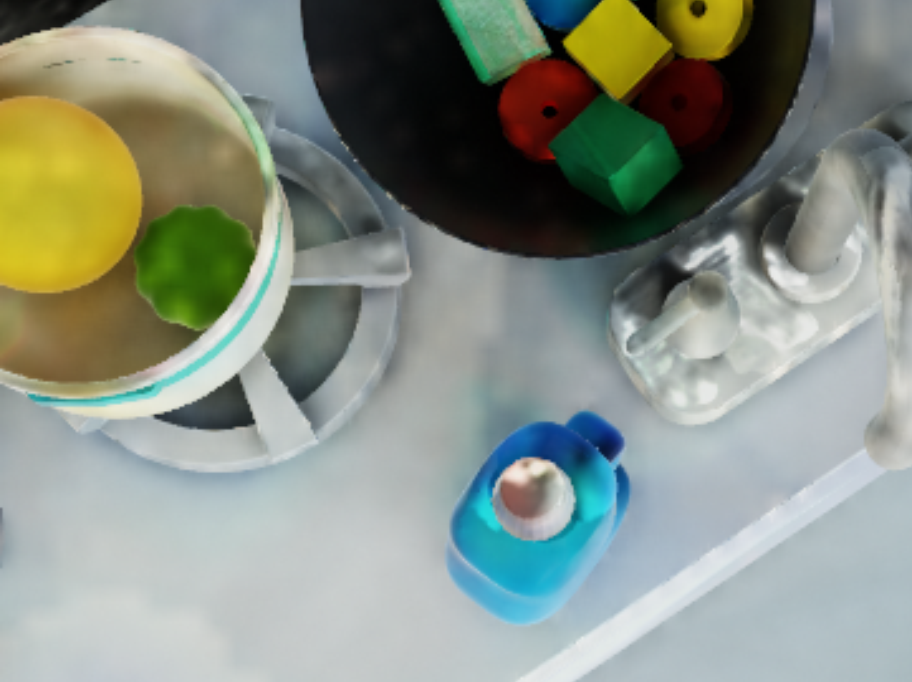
1. Could a parallel gripper set to 7 cm close around the yellow cube near (620, 61)?
1. No
2. Yes
2.
2. How much is the distance from the yellow cube near (620, 61) to the green block near (501, 6)?
1. 4.6 cm
2. 2.5 cm
1.
3. Report the depth value at the yellow cube near (620, 61).
1. 27.5 cm
2. 59.0 cm
3. 12.9 cm
4. 126.3 cm
2.
